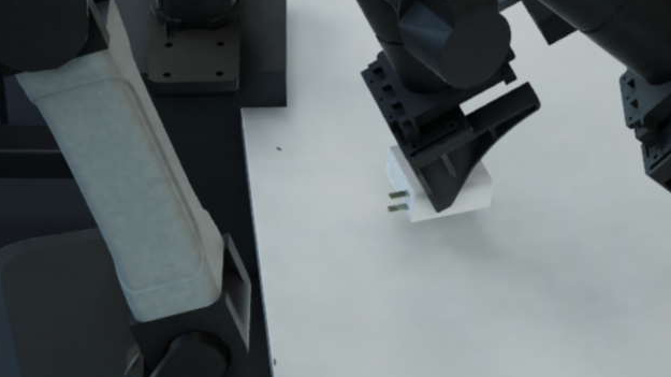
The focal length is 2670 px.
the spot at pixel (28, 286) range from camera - 7.1 feet.
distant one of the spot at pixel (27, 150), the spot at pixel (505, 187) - The spot at pixel (27, 150).
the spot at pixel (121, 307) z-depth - 7.1 feet.
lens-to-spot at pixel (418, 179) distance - 6.1 feet.
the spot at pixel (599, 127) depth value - 6.7 feet.
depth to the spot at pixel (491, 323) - 6.1 feet.
